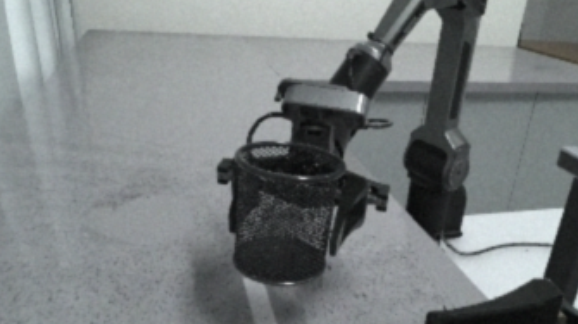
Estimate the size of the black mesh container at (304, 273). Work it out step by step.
True span ≈ 12.8 cm
Opposite edges: (288, 285), (291, 141)
Span in the image = √((291 - 288)² + (285 - 141)²) = 144 px
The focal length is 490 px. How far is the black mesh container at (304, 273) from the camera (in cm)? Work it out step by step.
Depth = focal length · true span / span in the image = 490 · 12.8 / 144 = 43.6 cm
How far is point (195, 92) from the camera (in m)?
1.175
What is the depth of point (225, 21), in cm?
201.0
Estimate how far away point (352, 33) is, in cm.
220.7
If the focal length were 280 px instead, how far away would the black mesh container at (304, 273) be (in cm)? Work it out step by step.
Depth = focal length · true span / span in the image = 280 · 12.8 / 144 = 24.9 cm
